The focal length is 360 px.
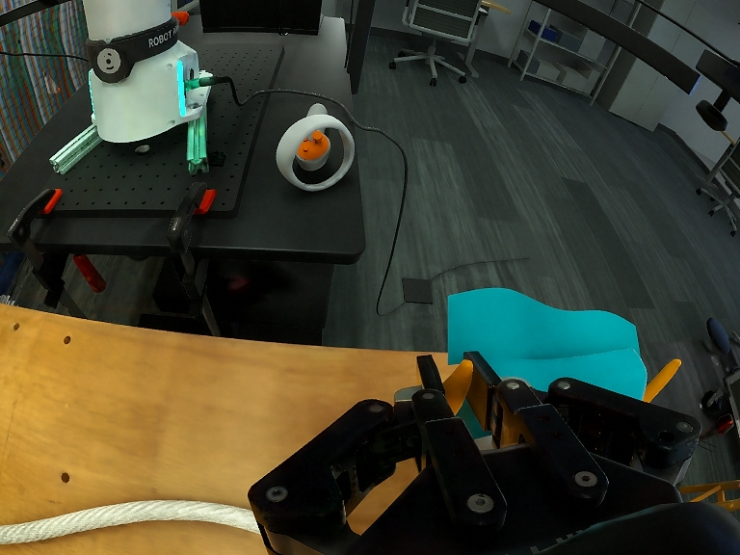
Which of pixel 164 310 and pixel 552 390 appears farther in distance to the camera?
pixel 164 310

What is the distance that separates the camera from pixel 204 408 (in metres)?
0.262

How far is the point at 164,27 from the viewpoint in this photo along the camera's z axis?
312 mm

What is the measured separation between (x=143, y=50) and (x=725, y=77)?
598mm

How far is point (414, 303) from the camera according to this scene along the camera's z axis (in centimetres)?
126.7

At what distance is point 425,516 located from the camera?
68 millimetres

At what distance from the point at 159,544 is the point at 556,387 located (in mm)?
283

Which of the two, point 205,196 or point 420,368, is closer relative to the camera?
point 420,368

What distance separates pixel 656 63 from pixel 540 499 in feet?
1.407

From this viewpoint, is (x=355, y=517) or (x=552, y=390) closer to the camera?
(x=552, y=390)

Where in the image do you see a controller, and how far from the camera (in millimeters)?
(298,140), 374 millimeters

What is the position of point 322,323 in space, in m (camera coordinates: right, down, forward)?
(-0.076, 0.073, 0.571)

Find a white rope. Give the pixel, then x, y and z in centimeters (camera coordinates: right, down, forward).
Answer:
[157, 514], at (-15.2, 16.9, 19.1)

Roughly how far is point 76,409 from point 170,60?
401mm

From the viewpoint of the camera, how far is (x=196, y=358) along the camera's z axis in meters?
0.285

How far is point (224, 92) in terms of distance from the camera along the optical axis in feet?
1.790

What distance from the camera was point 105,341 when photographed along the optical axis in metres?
0.273

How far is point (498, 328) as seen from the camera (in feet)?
0.624

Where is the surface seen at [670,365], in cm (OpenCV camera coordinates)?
(20.9, 6.1, 18.8)
